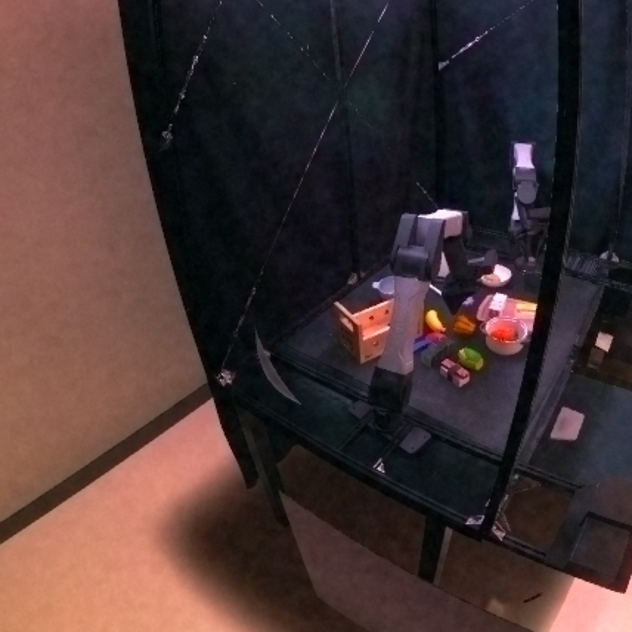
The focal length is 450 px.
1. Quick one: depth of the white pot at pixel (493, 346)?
About 112 cm.
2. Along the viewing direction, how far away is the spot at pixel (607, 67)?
About 108 cm.
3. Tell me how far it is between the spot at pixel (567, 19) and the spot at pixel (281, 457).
About 150 cm.
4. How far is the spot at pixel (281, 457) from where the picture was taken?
About 154 cm.
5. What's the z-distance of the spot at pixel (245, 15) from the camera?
About 86 cm.
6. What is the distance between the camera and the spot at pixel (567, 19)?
About 27 cm.
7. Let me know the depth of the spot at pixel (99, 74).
About 128 cm.
